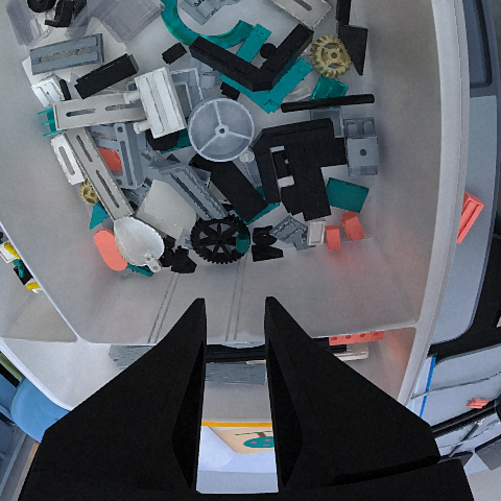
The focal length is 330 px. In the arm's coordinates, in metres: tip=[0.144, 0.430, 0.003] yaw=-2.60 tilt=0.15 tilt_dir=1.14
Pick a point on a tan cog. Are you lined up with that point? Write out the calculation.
Tan cog: at (342, 52)
Spot straight below the gripper: (251, 198)
Offset right in the picture ≈ 0.044 m
Offset up in the picture ≈ 0.082 m
Picture right, in the arm's axes = (cos(yaw), sin(yaw)) = (cos(-2.60), sin(-2.60)) = (-0.857, -0.516)
Picture up, in the arm's axes = (-sin(yaw), cos(yaw)) = (0.516, -0.857)
Move = offset right × picture right + offset up × picture up = 0.044 × (-0.857, -0.516) + 0.082 × (0.516, -0.857) = (0.005, -0.093) m
Goal = tip + move = (0.144, 0.430) + (0.005, -0.093) = (0.149, 0.337) m
Distance to move = √(0.005² + (-0.093)²) = 0.093 m
Lined up (within 0.02 m)? 0.093 ≥ 0.02, so no
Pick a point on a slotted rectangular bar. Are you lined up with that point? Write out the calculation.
Slotted rectangular bar: at (112, 116)
Spot straight below the gripper: (251, 198)
Offset right in the picture ≈ -0.073 m
Offset up in the picture ≈ 0.051 m
Picture right, in the arm's axes = (cos(yaw), sin(yaw)) = (cos(-2.60), sin(-2.60)) = (-0.857, -0.516)
Picture up, in the arm's axes = (-sin(yaw), cos(yaw)) = (0.516, -0.857)
Move = offset right × picture right + offset up × picture up = -0.073 × (-0.857, -0.516) + 0.051 × (0.516, -0.857) = (0.089, -0.006) m
Goal = tip + move = (0.144, 0.430) + (0.089, -0.006) = (0.233, 0.424) m
Distance to move = √(0.089² + (-0.006)²) = 0.089 m
Lined up (within 0.02 m)? 0.089 ≥ 0.02, so no
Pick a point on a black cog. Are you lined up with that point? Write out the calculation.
Black cog: at (204, 227)
Spot straight below the gripper: (251, 198)
Offset right in the picture ≈ -0.028 m
Offset up in the picture ≈ -0.020 m
Picture right, in the arm's axes = (cos(yaw), sin(yaw)) = (cos(-2.60), sin(-2.60)) = (-0.857, -0.516)
Picture up, in the arm's axes = (-sin(yaw), cos(yaw)) = (0.516, -0.857)
Move = offset right × picture right + offset up × picture up = -0.028 × (-0.857, -0.516) + (-0.020) × (0.516, -0.857) = (0.014, 0.032) m
Goal = tip + move = (0.144, 0.430) + (0.014, 0.032) = (0.158, 0.462) m
Distance to move = √(0.014² + 0.032²) = 0.035 m
Lined up (within 0.02 m)? 0.035 ≥ 0.02, so no
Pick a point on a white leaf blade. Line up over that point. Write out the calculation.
White leaf blade: at (136, 241)
Spot straight below the gripper: (251, 198)
Offset right in the picture ≈ -0.076 m
Offset up in the picture ≈ -0.035 m
Picture right, in the arm's axes = (cos(yaw), sin(yaw)) = (cos(-2.60), sin(-2.60)) = (-0.857, -0.516)
Picture up, in the arm's axes = (-sin(yaw), cos(yaw)) = (0.516, -0.857)
Move = offset right × picture right + offset up × picture up = -0.076 × (-0.857, -0.516) + (-0.035) × (0.516, -0.857) = (0.047, 0.069) m
Goal = tip + move = (0.144, 0.430) + (0.047, 0.069) = (0.191, 0.499) m
Distance to move = √(0.047² + 0.069²) = 0.083 m
Already lined up (within 0.02 m)? 0.083 ≥ 0.02, so no
